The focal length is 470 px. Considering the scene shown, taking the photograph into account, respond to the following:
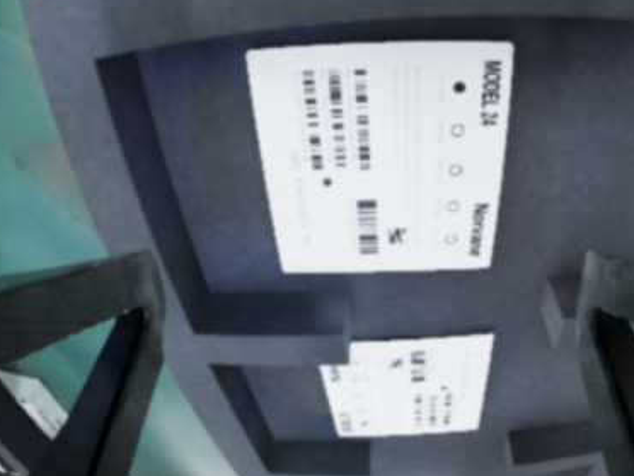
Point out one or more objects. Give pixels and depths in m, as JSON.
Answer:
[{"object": "white label card", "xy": [447, 389], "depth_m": 0.202}]

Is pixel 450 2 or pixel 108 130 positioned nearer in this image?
pixel 450 2

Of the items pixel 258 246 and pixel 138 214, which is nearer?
pixel 138 214

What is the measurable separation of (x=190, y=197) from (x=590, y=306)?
0.12m

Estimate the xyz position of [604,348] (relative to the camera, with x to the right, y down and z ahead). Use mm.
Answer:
(51, 21, 73)

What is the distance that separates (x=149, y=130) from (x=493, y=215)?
4.35 inches

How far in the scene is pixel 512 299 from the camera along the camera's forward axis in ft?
0.55

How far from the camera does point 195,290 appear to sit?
0.546 feet

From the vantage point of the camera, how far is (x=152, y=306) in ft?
0.28

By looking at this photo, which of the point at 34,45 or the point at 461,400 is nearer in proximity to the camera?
the point at 34,45

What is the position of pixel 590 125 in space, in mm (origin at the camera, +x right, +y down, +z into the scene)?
(82, -33, 122)

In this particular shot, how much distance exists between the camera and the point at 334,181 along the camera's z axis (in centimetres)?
14.2

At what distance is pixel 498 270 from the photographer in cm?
15.9

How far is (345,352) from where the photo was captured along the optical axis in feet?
0.53

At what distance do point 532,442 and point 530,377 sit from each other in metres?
0.05

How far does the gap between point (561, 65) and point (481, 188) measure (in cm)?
4.4

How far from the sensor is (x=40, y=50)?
10.4 cm

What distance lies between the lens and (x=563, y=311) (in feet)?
0.47
